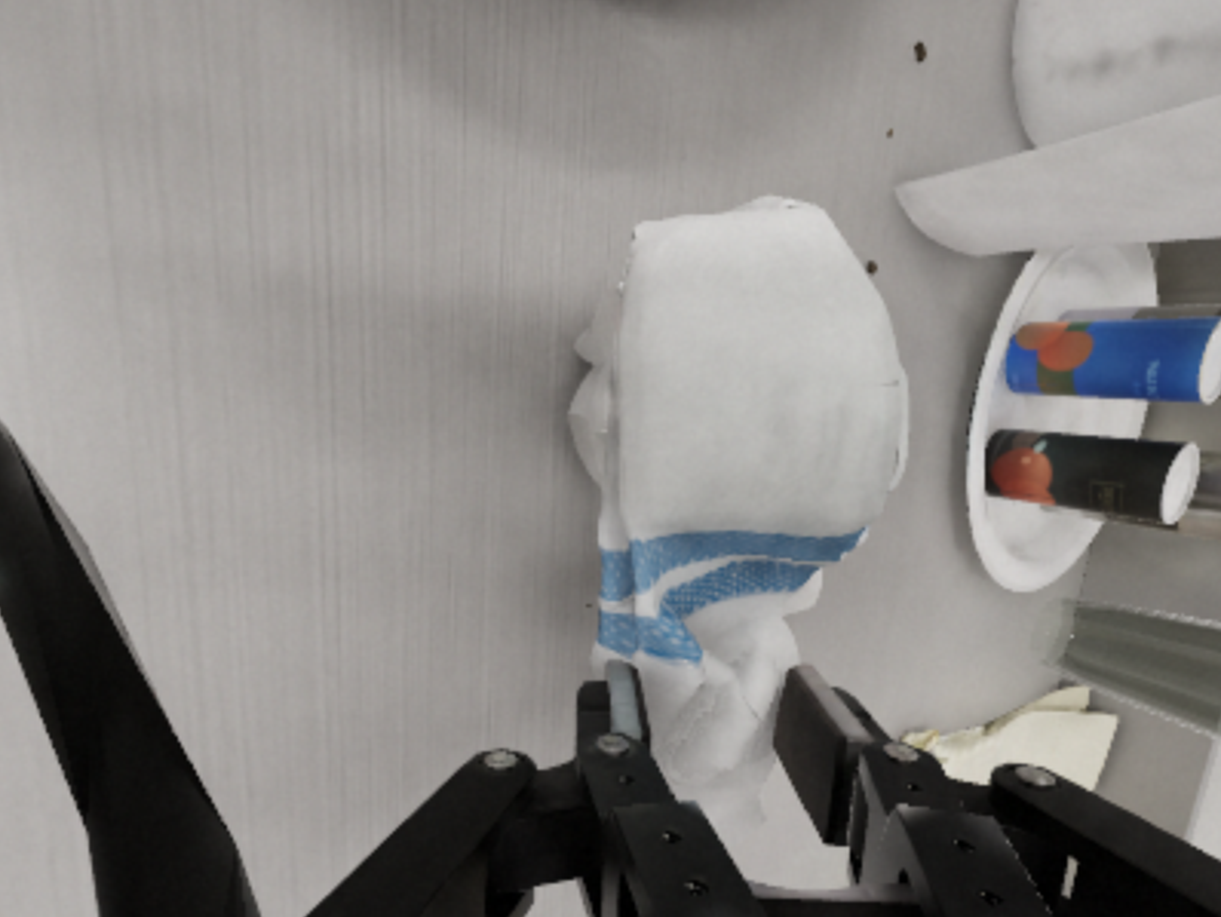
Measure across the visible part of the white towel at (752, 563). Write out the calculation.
Actual size ~ 11.9 cm
Edges: (721, 215), (771, 769)
Size in pixels = sqrt((771 - 721)**2 + (769 - 215)**2) = 556 px
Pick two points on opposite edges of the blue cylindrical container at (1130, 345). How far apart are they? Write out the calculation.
Actual size ~ 4.0 cm
Edges: (1121, 318), (1121, 397)
Size in pixels = 397 - 318 = 79 px
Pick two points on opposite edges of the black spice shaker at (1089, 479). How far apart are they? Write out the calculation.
Actual size ~ 4.0 cm
Edges: (1087, 511), (1094, 436)
Size in pixels = sqrt((1094 - 1087)**2 + (511 - 436)**2) = 75 px
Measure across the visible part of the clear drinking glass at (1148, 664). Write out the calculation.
Actual size ~ 6.4 cm
Edges: (1137, 708), (1161, 613)
Size in pixels = sqrt((1161 - 1137)**2 + (708 - 613)**2) = 98 px
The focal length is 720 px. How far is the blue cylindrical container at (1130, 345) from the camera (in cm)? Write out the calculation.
Depth = focal length * actual size / size in pixels = 720 * 4.0 / 79 = 36.5 cm
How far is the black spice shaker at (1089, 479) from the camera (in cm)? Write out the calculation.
Depth = focal length * actual size / size in pixels = 720 * 4.0 / 75 = 38.4 cm
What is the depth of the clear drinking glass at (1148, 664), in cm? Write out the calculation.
Depth = focal length * actual size / size in pixels = 720 * 6.4 / 98 = 47.0 cm
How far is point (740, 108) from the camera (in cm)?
27.2
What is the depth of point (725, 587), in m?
0.16
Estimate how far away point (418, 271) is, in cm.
21.9
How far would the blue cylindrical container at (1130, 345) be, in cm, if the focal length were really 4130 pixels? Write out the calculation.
Depth = focal length * actual size / size in pixels = 4130 * 4.0 / 79 = 209.1 cm
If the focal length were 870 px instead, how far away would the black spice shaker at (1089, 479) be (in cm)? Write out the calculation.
Depth = focal length * actual size / size in pixels = 870 * 4.0 / 75 = 46.4 cm
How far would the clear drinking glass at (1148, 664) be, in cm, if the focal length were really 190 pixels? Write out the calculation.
Depth = focal length * actual size / size in pixels = 190 * 6.4 / 98 = 12.4 cm
